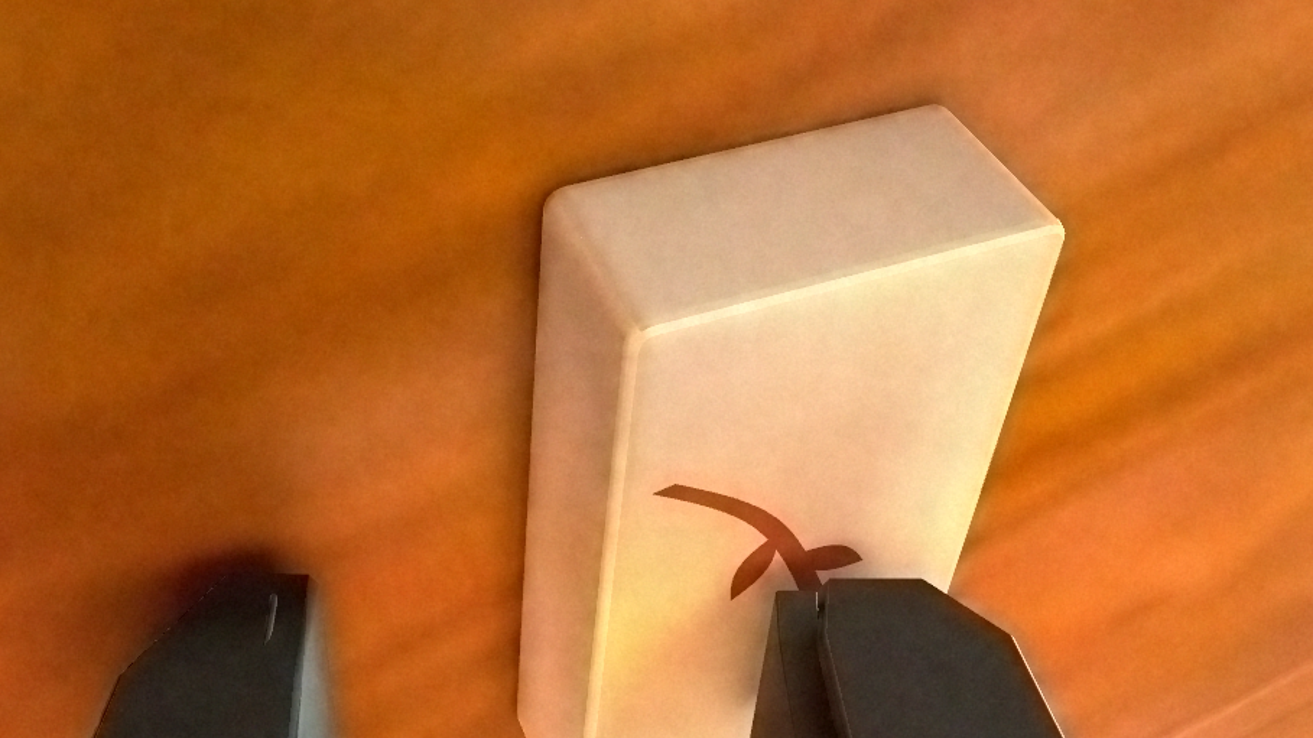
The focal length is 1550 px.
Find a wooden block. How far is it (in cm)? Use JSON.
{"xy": [746, 394], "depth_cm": 9.5}
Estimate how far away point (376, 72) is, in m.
0.09
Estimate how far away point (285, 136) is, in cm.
9.0
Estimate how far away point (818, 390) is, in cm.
9.8
